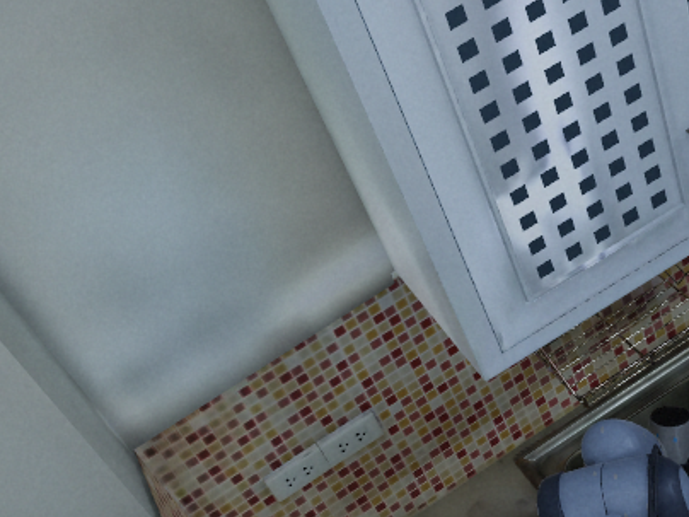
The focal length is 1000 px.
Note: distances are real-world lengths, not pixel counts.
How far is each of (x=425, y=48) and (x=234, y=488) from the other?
103.6 cm

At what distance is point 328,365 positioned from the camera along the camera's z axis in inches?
73.32

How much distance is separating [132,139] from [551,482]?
792mm

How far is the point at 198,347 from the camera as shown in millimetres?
1722

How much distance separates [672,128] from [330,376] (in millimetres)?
769

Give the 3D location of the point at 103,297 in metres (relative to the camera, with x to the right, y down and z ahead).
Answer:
(-0.388, 0.063, 1.589)

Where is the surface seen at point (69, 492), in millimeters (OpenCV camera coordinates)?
(-420, 354, 1525)

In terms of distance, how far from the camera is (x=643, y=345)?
2215 millimetres

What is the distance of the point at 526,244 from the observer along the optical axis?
1.454 m

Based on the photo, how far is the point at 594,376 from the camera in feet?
7.216

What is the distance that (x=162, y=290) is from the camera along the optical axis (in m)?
1.631

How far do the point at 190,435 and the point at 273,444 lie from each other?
0.178 m

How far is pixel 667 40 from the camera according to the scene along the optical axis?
1.357 m

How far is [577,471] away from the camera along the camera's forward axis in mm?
1496
